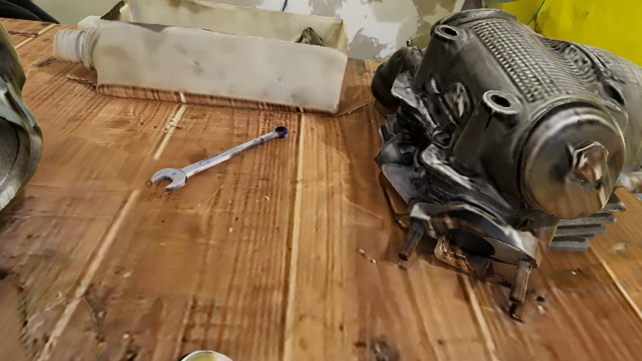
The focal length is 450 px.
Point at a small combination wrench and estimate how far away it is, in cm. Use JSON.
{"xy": [278, 132], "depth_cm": 34.8}
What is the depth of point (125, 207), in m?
0.264
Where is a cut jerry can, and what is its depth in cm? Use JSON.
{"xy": [215, 57], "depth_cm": 36.7}
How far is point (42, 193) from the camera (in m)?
0.264
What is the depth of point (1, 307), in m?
0.200
